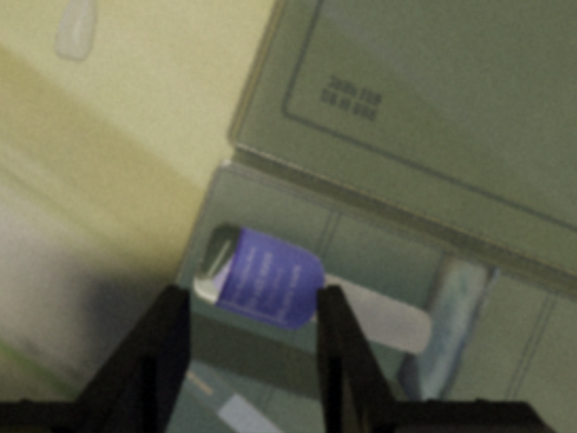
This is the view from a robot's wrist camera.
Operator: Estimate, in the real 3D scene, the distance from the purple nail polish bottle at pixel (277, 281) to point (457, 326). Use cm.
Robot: about 6.6cm
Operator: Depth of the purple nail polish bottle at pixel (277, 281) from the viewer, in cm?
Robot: about 17.4cm
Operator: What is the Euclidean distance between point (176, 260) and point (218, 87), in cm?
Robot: about 6.8cm
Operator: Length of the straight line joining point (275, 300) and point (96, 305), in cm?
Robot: about 7.4cm
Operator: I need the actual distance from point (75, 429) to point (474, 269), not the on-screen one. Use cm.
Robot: about 14.4cm
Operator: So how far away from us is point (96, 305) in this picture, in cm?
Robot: about 20.2cm
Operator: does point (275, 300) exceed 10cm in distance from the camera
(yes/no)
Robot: yes
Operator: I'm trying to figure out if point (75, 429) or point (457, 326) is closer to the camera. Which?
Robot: point (75, 429)
